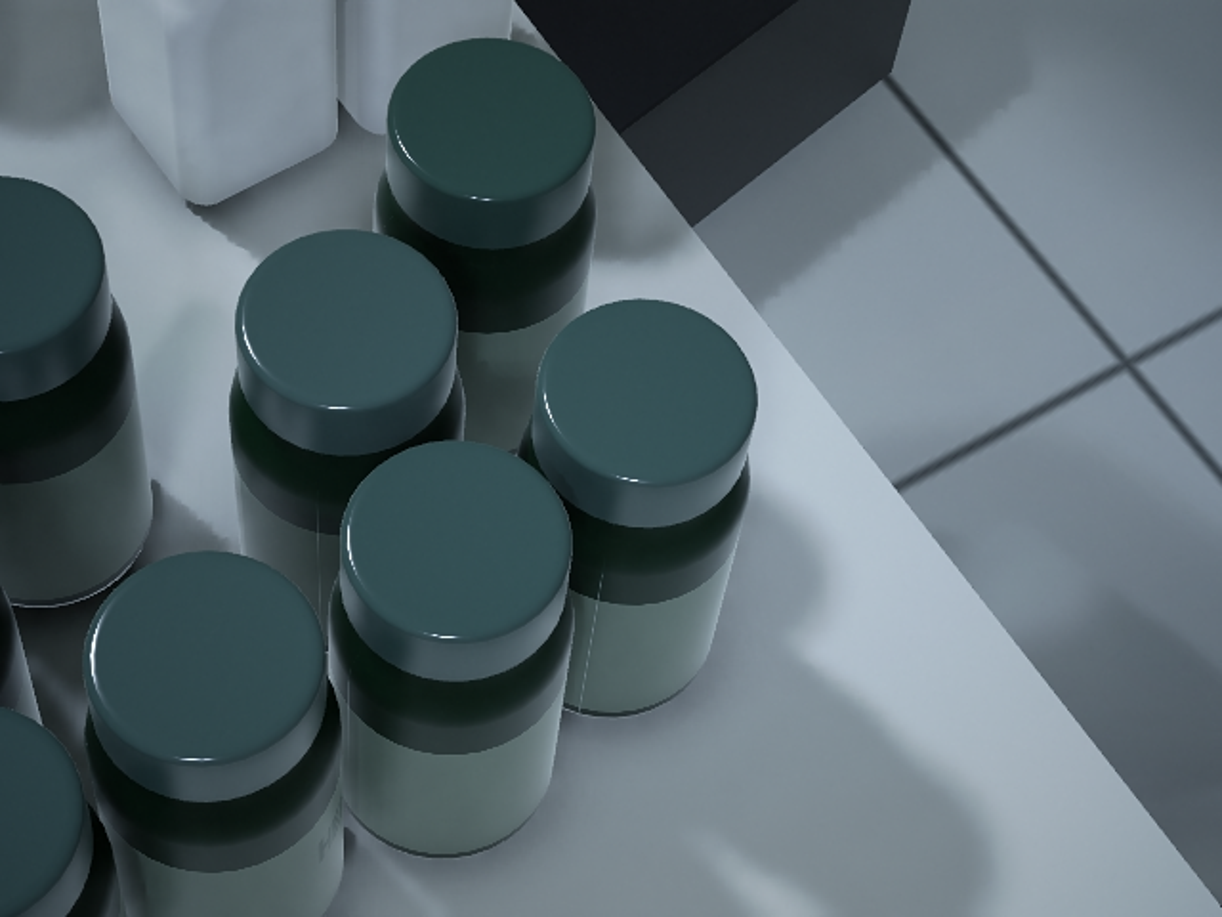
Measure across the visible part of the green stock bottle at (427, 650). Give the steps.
True size ≈ 4.8 cm
Edge pixels: (328, 650), (570, 650)
Size in the image = 570 - 328 = 242 px
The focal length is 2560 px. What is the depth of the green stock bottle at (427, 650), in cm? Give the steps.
Distance from the camera = focal length * true size / size in the image = 2560 * 4.8 / 242 = 50.8 cm
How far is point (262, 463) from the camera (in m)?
0.521
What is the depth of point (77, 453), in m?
0.532
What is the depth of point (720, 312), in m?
0.640
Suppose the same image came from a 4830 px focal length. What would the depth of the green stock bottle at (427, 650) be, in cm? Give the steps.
Distance from the camera = focal length * true size / size in the image = 4830 * 4.8 / 242 = 95.8 cm
